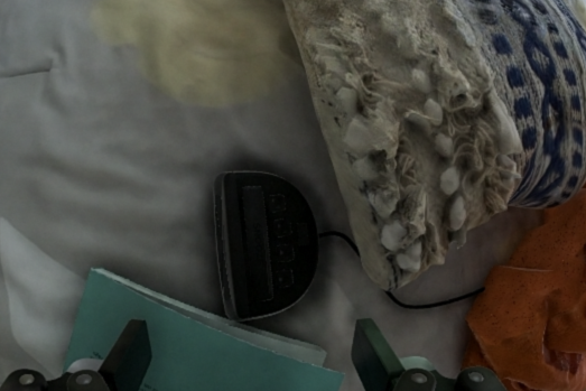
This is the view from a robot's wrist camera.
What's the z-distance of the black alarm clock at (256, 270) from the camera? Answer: Around 0.18 m.
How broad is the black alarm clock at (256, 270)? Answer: Around 0.07 m.
